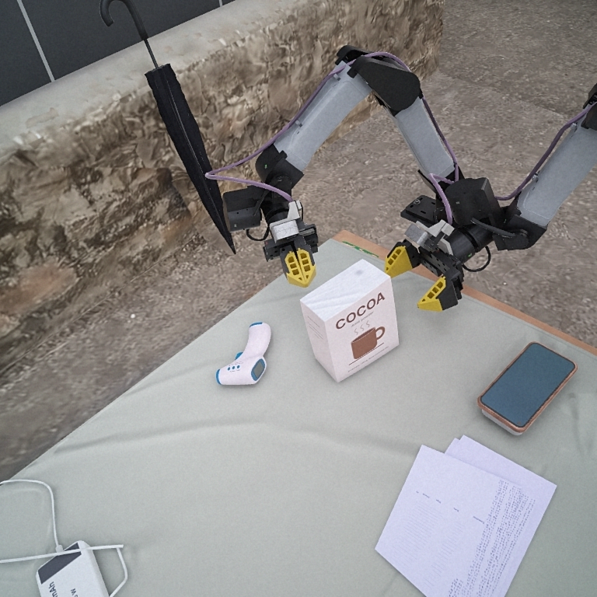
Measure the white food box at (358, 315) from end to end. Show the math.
Actual size ≈ 16.9 cm
Opposite edges: (311, 346), (393, 293)
Size in pixels = sqrt((393 - 311)^2 + (346 - 293)^2) = 98 px
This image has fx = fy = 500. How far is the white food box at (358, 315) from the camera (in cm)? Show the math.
Distance = focal length * actual size / size in pixels = 500 * 16.9 / 98 = 86.2 cm
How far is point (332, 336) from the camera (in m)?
0.797
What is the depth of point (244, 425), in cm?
85.1
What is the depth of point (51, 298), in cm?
157.6
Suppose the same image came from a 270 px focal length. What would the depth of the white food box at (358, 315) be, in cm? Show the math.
Distance = focal length * actual size / size in pixels = 270 * 16.9 / 98 = 46.6 cm
